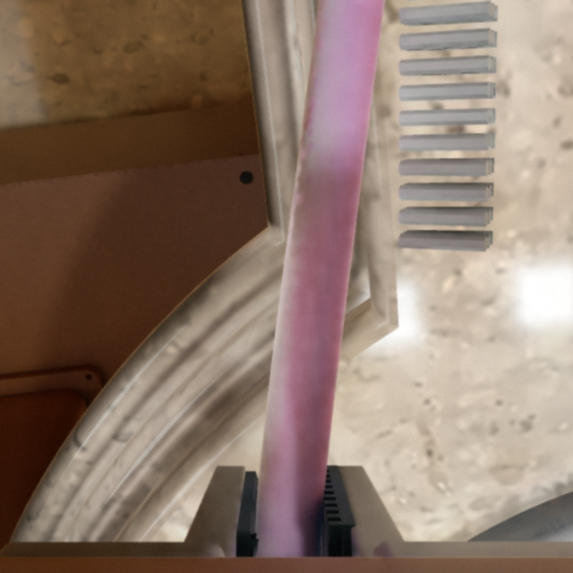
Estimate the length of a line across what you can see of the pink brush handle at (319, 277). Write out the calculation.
Actual size ≈ 1.1 cm
Opposite edges: (283, 274), (349, 281)
Size in the image = √((349 - 283)² + (281 - 274)²) = 66 px
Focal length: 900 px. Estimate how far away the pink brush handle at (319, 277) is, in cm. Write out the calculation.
Depth = focal length × actual size / size in the image = 900 × 1.1 / 66 = 15.0 cm
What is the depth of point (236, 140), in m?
0.85
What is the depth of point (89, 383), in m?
0.88
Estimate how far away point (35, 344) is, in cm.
87.7
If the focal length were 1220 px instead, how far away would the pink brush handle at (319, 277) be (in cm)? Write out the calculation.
Depth = focal length × actual size / size in the image = 1220 × 1.1 / 66 = 20.3 cm
